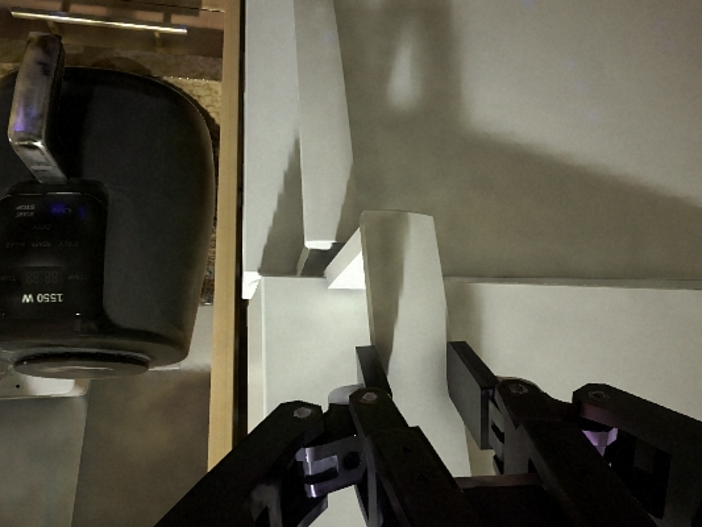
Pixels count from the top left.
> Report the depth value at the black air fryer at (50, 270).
15.3 inches.
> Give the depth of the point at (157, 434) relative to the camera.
36.6 inches.
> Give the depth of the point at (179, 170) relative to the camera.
19.2 inches.
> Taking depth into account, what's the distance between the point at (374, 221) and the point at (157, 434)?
37.6 inches.
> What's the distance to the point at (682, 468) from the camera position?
3.9 inches.
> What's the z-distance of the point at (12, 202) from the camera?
15.5 inches.
